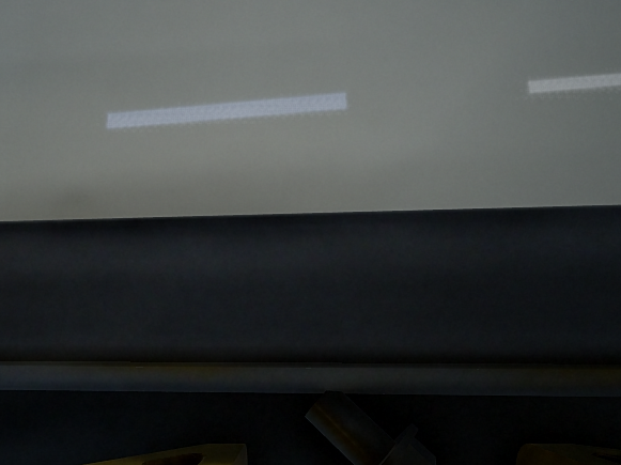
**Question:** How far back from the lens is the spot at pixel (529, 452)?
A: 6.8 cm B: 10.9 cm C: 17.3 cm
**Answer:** A

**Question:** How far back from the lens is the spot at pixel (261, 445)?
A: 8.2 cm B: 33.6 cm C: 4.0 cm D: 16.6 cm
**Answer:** A

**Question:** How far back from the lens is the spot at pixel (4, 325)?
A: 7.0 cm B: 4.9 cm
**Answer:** B

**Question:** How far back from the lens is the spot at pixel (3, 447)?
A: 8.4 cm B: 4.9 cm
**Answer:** A

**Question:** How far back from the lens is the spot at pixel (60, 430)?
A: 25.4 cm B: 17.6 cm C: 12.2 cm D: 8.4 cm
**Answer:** D

